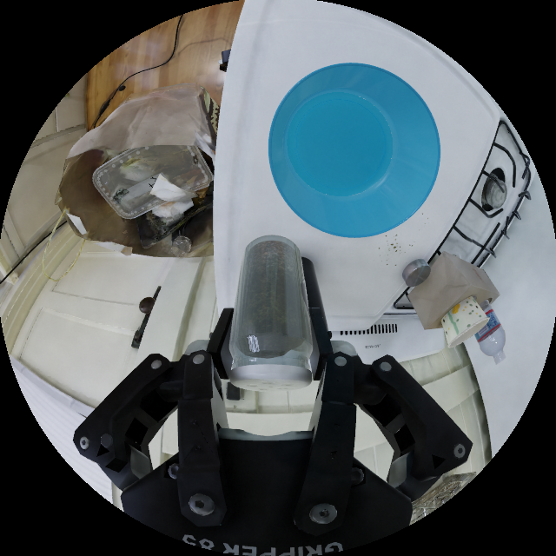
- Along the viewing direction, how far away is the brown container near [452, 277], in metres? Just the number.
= 0.21
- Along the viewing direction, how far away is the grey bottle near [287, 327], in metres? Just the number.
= 0.08
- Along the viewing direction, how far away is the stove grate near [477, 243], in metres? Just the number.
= 0.22
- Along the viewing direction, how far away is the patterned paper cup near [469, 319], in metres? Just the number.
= 0.18
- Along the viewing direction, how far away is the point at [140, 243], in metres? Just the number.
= 0.36
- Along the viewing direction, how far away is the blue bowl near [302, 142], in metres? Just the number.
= 0.12
